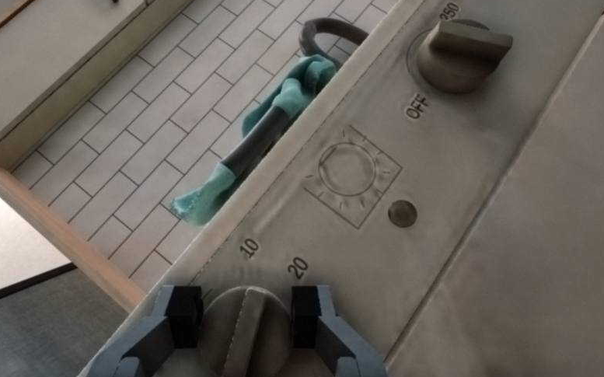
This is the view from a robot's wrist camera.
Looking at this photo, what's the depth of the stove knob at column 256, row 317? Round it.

About 12 cm.

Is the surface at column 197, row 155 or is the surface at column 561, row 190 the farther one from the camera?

The surface at column 197, row 155.

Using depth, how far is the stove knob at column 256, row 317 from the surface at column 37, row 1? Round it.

About 56 cm.

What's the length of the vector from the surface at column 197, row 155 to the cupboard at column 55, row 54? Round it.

About 22 cm.

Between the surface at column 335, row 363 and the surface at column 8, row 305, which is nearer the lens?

The surface at column 335, row 363.

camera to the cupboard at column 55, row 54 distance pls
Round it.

About 42 cm.

